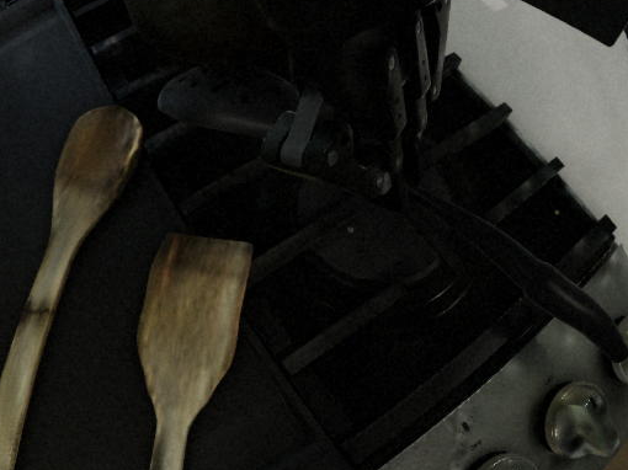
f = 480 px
- Compute the depth of the light wooden spatula at pixel (180,388) in camera coordinates. Answer in centimeters. Format: JSON
- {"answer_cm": 25.5}
- What's the camera's distance to the wooden spoon at pixel (92,156)? Answer in centimeters. Format: JSON
- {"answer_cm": 30.8}
- How far away from the viewer does the surface at (64,270) sit? Answer in centimeters. Format: JSON
- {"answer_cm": 27.6}
- What distance separates the black stovetop grate at pixel (256,305) from the wooden spoon at pixel (92,156)? Answer in centimeters. Format: JSON
- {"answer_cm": 15.5}
- Is it the surface at (291,309) or the range knob at pixel (579,412) that's farther from the camera? Format: JSON
- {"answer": "surface at (291,309)"}
- Checking: how far is the surface at (500,257) from my camera right now? Answer in centimeters. Format: JSON
- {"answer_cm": 24.0}
